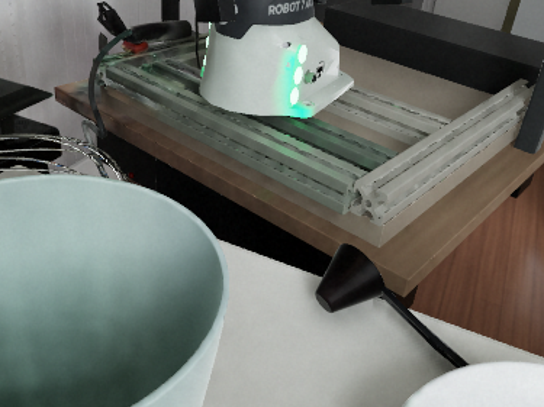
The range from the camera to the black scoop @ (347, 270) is 12.0 inches.
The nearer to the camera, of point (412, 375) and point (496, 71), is point (412, 375).
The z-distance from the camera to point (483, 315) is 66.1 inches.
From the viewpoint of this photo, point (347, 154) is 26.7 inches away.
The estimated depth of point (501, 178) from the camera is 31.3 inches.
